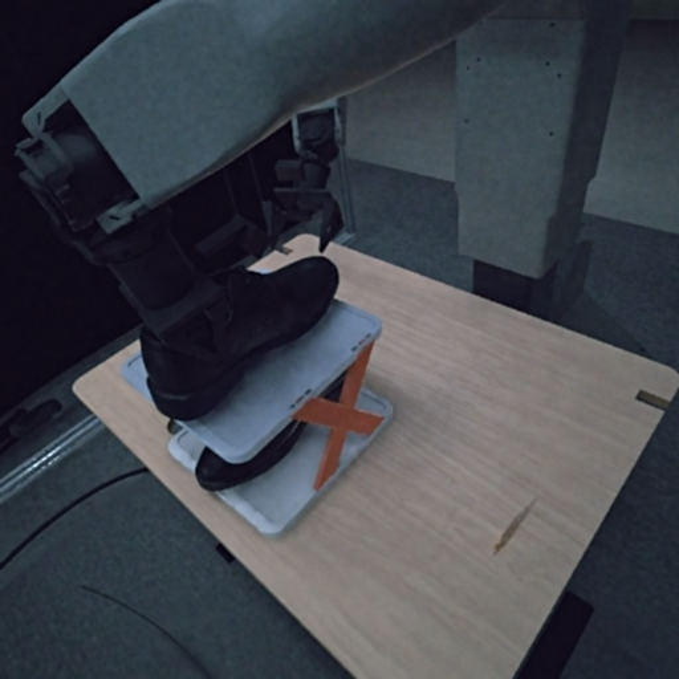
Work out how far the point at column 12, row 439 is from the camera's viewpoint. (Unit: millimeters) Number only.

1782

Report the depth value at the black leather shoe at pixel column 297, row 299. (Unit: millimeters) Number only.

607

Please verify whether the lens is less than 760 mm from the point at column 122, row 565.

No.

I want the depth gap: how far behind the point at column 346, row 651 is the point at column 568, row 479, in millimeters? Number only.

108

